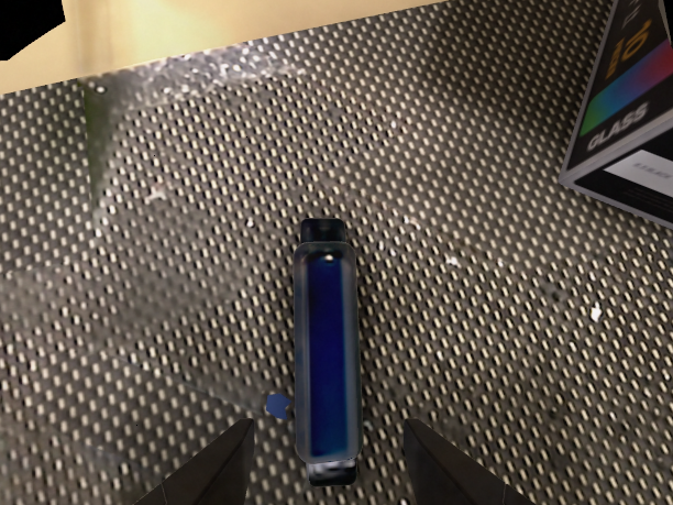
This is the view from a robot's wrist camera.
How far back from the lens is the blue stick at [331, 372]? 13.7 cm
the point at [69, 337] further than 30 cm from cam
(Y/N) N
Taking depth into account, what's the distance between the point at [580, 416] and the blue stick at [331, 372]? 11.9 cm
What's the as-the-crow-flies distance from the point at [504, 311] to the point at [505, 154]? 8.4 cm
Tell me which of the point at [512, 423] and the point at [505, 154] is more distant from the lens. The point at [505, 154]
